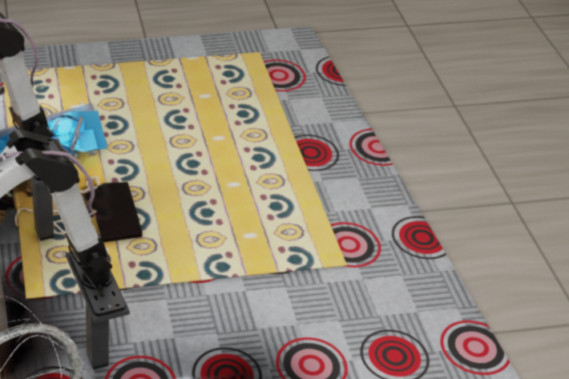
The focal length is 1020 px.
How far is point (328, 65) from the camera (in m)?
3.33
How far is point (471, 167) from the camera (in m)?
3.00
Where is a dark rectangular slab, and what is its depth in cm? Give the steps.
Location: (110, 214)
Edge pixels: (95, 218), (134, 206)
Apparent span = sqrt((134 - 95)^2 + (218 - 206)^2) = 41 px
Actual span: about 11.6 cm
Distance from the camera = focal length * actual span / apparent span = 1020 * 11.6 / 41 = 288.6 cm
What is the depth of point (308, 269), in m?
2.69
